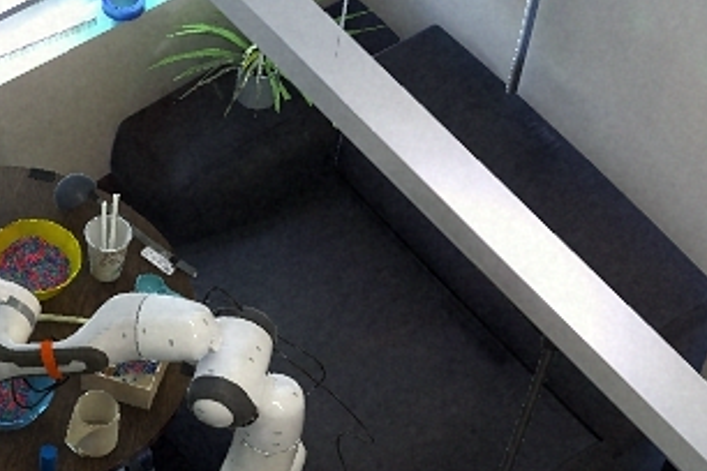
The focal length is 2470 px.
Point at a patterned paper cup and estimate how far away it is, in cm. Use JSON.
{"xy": [100, 264], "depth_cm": 462.4}
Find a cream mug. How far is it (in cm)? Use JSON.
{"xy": [98, 432], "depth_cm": 437.4}
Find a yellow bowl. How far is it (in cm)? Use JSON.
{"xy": [49, 229], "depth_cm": 467.0}
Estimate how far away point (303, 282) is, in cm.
550.5
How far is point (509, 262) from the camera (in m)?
3.037
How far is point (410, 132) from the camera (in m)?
3.149
